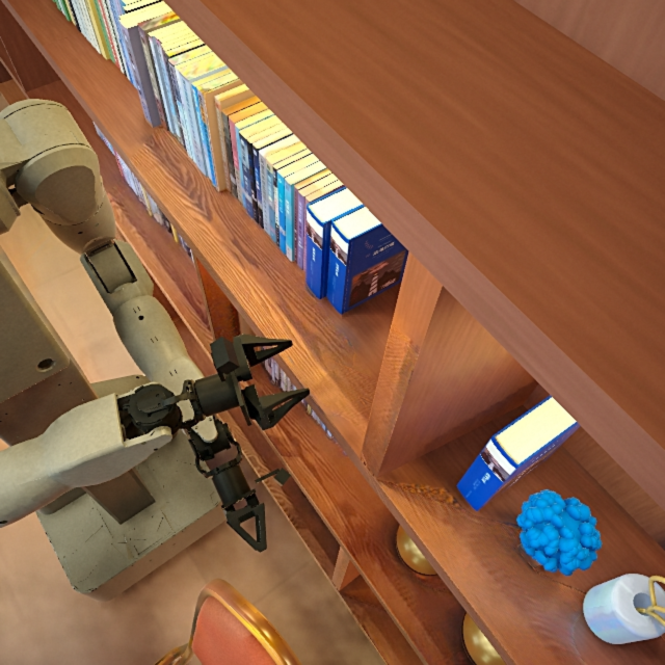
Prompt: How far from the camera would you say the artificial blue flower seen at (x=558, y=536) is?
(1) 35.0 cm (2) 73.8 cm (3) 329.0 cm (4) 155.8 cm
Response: (2) 73.8 cm

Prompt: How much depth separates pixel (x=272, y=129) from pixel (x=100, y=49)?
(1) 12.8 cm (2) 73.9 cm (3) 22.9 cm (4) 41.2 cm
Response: (4) 41.2 cm

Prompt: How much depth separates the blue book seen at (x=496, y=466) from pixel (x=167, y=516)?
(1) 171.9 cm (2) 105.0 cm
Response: (2) 105.0 cm

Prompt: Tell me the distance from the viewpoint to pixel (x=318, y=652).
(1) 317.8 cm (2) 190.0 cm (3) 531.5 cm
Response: (2) 190.0 cm

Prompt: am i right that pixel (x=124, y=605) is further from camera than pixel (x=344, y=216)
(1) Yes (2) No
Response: (1) Yes

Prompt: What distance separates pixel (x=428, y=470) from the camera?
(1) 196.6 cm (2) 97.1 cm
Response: (2) 97.1 cm

